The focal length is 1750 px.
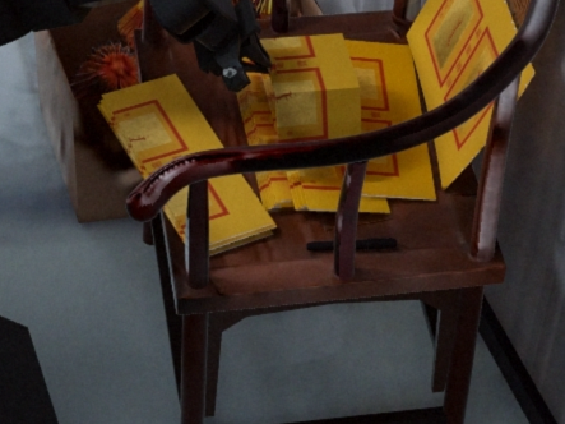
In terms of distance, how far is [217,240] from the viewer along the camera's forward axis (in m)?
2.385

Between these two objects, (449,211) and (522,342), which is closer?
(449,211)

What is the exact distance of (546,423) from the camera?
2.732 m

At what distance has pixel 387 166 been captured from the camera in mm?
2507

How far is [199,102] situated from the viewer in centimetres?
260.3

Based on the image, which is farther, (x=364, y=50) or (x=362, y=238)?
(x=364, y=50)

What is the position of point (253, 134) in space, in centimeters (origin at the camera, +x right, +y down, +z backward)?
(-4.3, -11.2, -254.1)

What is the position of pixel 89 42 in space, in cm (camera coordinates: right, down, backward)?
(-34.9, -30.6, -316.8)

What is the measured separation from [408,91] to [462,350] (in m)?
0.399

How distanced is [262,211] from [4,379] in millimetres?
445

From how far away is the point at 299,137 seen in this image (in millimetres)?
2423

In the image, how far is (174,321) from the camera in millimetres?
2790

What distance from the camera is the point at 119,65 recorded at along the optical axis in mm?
2891

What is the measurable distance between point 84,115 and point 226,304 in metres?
0.631

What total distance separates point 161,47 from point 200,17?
388 mm

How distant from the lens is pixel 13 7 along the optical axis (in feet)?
7.840

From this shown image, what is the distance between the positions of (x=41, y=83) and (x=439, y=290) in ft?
3.341

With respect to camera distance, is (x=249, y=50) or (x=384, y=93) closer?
(x=249, y=50)

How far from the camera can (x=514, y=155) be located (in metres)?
2.664

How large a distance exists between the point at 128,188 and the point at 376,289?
2.461 feet

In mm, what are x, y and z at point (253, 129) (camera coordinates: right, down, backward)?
(-43, -120, -2544)

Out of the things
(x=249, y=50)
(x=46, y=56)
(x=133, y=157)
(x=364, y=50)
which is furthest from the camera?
(x=46, y=56)

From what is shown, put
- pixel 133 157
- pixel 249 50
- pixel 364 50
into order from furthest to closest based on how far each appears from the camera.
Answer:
pixel 364 50 → pixel 133 157 → pixel 249 50
